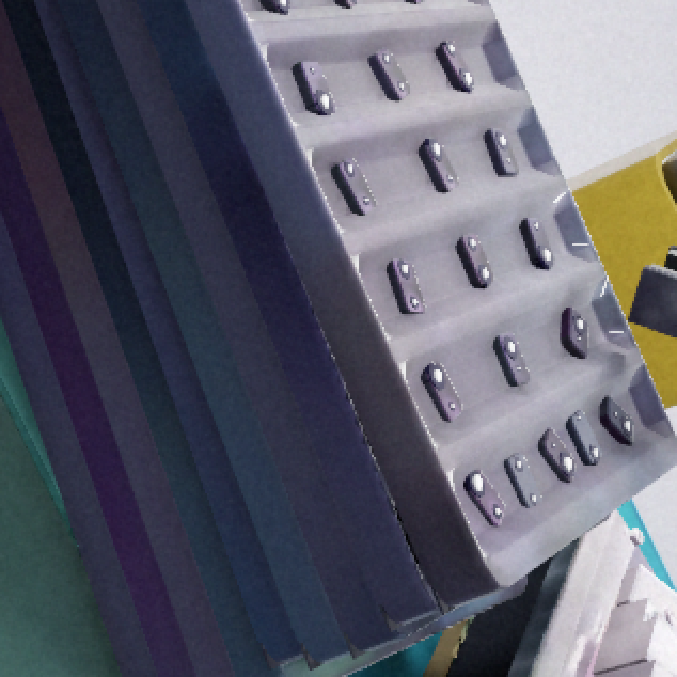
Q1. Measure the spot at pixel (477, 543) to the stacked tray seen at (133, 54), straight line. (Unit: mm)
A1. 188

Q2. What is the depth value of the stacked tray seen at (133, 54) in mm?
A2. 602

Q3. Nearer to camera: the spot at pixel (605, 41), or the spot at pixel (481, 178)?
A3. spot at pixel (481, 178)

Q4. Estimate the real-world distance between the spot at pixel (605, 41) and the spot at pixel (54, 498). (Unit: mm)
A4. 1862

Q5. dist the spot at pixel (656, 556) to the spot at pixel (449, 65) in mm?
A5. 426

